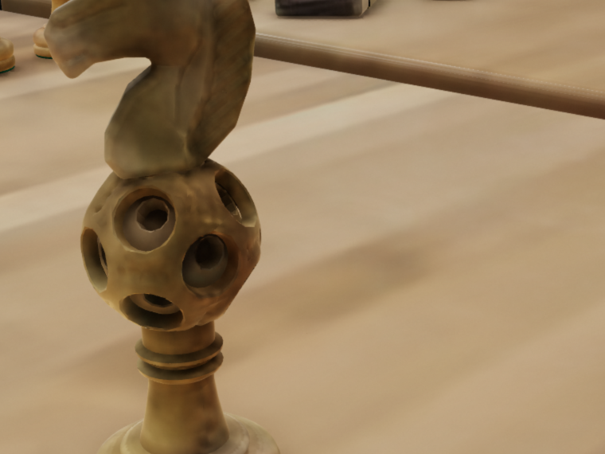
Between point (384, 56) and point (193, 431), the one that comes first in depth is point (193, 431).
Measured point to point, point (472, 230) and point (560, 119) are 4.4 in apart.
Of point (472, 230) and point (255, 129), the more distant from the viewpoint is point (255, 129).
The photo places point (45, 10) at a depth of 27.1 in.
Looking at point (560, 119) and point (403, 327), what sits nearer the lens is point (403, 327).
